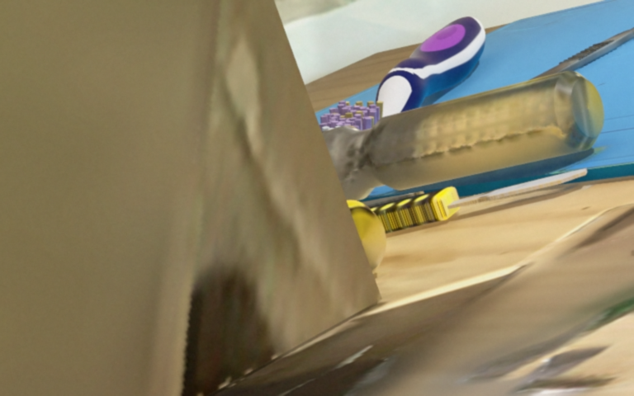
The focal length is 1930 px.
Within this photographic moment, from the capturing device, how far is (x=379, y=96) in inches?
23.61

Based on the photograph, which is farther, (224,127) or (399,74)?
(399,74)

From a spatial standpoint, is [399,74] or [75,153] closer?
[75,153]

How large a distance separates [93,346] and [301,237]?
53 mm

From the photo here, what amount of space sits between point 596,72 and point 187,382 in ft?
0.80

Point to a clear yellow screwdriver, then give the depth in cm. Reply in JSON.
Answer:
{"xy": [518, 123], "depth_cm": 45.3}

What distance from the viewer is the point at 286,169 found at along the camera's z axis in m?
0.39

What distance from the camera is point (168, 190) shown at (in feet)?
1.21

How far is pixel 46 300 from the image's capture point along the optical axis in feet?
1.16

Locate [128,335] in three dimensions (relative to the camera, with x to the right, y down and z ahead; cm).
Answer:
(-3.5, 2.6, 36.2)

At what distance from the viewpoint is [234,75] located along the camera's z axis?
0.38 meters

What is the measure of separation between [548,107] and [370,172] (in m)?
0.06

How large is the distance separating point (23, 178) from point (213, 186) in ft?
0.14

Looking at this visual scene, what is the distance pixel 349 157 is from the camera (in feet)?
1.60

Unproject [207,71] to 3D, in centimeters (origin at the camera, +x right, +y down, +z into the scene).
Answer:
(-2.1, -2.5, 37.8)

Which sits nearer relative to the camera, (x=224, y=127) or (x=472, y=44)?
(x=224, y=127)

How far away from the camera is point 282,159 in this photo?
1.269 feet

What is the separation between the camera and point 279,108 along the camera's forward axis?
1.271ft
